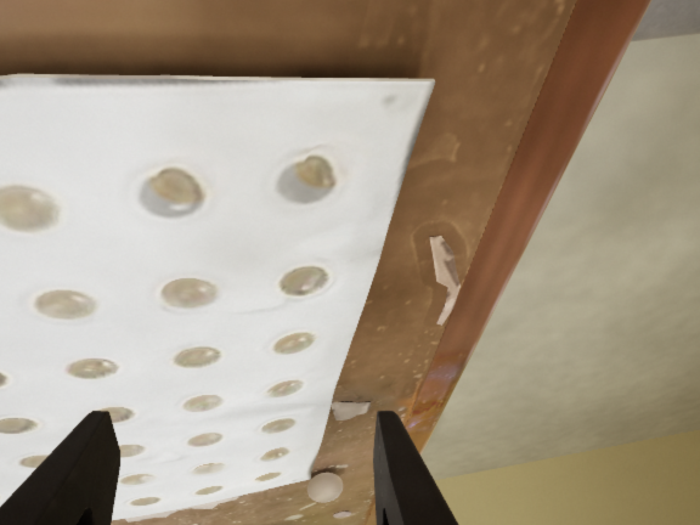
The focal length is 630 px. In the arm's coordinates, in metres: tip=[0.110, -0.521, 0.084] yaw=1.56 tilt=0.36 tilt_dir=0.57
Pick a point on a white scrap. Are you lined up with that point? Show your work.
White scrap: at (447, 280)
Where the gripper would land: (209, 174)
Offset right in the picture ~ 0.085 m
Offset up in the picture ~ -0.104 m
Picture right, in the arm's axes = (cos(yaw), sin(yaw)) = (cos(1.56), sin(1.56)) = (0.011, 1.000)
Picture up, in the arm's axes = (-sin(yaw), cos(yaw)) = (-1.000, 0.011)
Move = offset right * picture right + offset up * picture up = 0.085 * (0.011, 1.000) + (-0.104) * (-1.000, 0.011) = (0.105, 0.084) m
Target = tip + move = (0.110, -0.521) + (0.105, 0.084) = (0.215, -0.437) m
Length of the move = sqrt(0.105**2 + 0.084**2) = 0.134 m
Lined up (within 0.02 m)? 0.134 >= 0.02, so no
